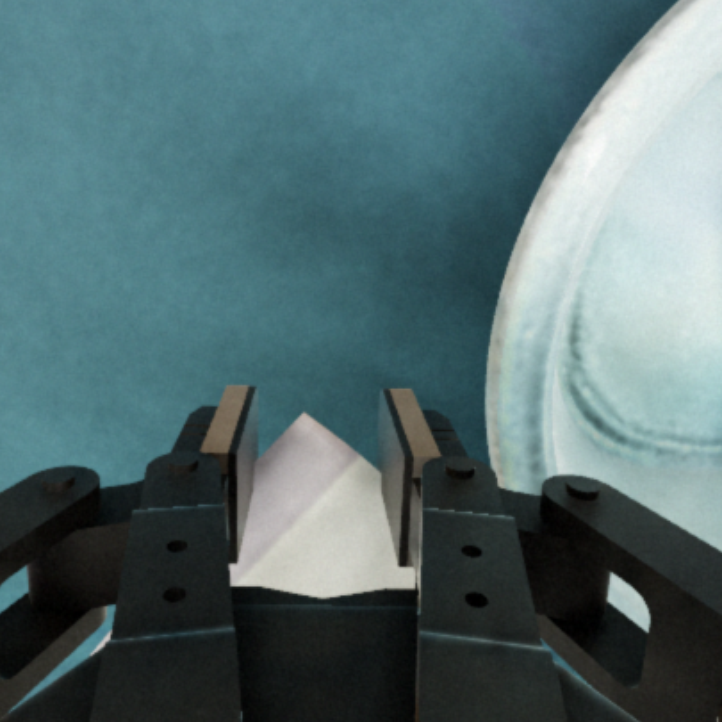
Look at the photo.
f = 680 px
The actual distance between pixel (580, 2) and pixel (209, 241) is close to 15.0 centimeters.
The difference in camera distance, pixel (209, 241) minus pixel (237, 530), is 11.4 centimeters.
The depth at pixel (580, 2) is 22.0 centimeters.
